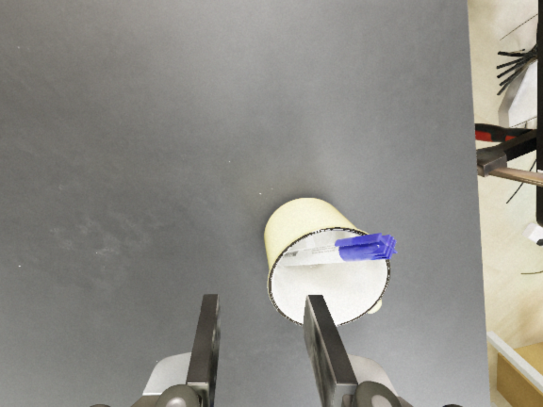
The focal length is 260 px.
Query: The spot at [180, 387] closer than the white marker seen at [304, 254]?
Result: Yes
Query: Tell me the distance from the viewpoint to the spot at [212, 292].
Result: Around 30.2 cm
Query: Between the spot at [186, 333] and the spot at [152, 188], which is nearer the lens?
Result: The spot at [152, 188]
